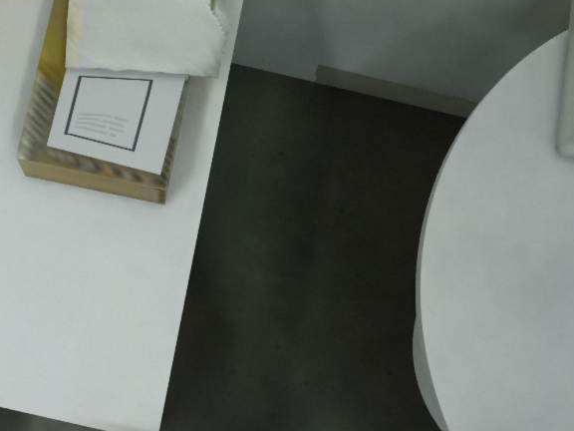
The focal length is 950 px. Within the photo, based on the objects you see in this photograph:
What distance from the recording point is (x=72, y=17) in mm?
1169

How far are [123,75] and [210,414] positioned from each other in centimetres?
94.3

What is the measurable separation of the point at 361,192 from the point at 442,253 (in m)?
0.792

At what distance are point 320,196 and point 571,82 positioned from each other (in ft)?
2.640

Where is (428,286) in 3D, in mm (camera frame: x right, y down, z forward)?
(188, 95, 1269)

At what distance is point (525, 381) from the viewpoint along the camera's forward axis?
1258mm

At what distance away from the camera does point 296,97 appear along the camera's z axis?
209.5 cm

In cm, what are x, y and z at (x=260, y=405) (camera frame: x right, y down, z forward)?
(-5.4, 38.7, 193.5)

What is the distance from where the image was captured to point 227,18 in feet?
3.921

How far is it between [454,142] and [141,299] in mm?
483

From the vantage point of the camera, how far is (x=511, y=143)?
4.370 feet

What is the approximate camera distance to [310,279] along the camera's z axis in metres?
2.007

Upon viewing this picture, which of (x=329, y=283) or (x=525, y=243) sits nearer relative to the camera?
(x=525, y=243)

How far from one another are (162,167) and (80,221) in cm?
14.3

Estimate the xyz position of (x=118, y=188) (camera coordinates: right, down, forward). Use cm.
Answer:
(-21.0, -3.4, 118.6)

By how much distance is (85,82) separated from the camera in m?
1.162

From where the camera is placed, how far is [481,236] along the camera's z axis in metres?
1.295

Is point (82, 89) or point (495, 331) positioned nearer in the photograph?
point (82, 89)

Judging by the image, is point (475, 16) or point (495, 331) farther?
point (475, 16)

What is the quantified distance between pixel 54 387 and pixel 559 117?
777mm

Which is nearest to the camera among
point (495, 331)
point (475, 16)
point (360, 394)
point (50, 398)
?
point (50, 398)

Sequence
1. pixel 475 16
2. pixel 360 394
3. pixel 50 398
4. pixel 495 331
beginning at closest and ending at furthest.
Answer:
pixel 50 398, pixel 495 331, pixel 475 16, pixel 360 394

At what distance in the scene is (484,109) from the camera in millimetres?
1338
